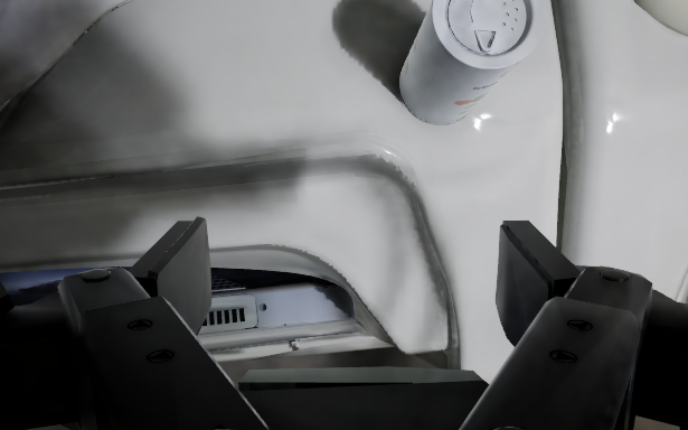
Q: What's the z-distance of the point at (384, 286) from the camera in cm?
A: 36.3 cm.
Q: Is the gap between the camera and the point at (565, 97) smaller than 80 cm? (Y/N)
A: Y.
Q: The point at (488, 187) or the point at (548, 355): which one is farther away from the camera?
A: The point at (488, 187).
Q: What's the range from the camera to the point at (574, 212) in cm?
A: 33.6 cm.
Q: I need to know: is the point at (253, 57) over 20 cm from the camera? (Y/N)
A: Y.
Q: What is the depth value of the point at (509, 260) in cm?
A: 13.6 cm.
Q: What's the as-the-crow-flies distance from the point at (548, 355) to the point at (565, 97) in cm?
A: 28.7 cm.
